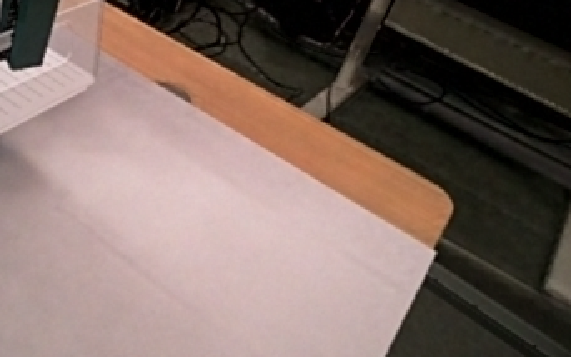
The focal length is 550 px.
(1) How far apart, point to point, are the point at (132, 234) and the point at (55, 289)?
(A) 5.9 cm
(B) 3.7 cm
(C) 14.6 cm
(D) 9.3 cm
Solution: (A)
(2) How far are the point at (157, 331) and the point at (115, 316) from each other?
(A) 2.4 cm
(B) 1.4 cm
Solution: (A)
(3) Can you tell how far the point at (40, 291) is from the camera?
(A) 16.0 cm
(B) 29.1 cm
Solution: (B)
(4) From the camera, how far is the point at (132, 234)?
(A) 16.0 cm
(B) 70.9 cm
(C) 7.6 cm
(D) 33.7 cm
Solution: (D)
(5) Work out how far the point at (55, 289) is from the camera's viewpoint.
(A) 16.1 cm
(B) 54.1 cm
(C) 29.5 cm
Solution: (C)
